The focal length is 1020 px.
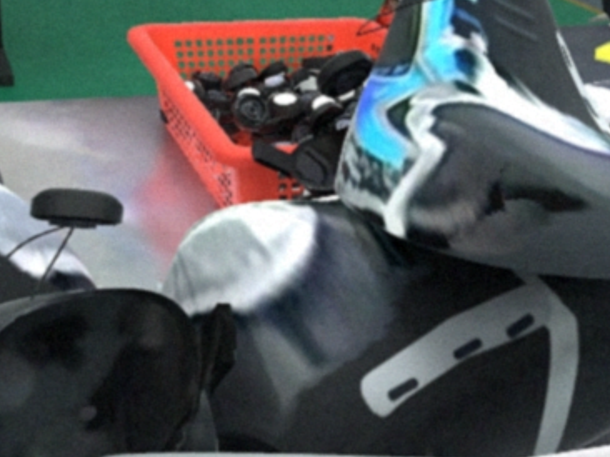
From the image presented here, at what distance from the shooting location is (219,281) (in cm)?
42.5

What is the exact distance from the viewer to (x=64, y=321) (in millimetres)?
328

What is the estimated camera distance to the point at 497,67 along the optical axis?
1.349ft

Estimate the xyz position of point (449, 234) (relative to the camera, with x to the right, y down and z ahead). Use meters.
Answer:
(0.051, 0.002, 0.363)

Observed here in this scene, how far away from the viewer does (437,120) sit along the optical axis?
39.3cm

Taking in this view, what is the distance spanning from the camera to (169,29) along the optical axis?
853mm

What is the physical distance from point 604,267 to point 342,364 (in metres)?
0.115

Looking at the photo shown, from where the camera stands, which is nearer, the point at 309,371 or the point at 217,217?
the point at 309,371

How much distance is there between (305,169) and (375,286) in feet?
0.610

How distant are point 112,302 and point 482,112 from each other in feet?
0.513

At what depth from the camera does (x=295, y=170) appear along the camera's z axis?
0.588m

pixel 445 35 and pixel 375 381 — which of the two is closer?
pixel 375 381

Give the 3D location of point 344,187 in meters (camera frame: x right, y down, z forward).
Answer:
(0.017, -0.018, 0.443)

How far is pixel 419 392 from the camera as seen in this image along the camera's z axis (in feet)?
1.318

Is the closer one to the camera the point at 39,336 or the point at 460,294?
the point at 39,336

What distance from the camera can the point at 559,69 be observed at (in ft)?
1.431

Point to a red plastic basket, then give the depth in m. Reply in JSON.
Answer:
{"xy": [154, 52], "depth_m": 0.783}
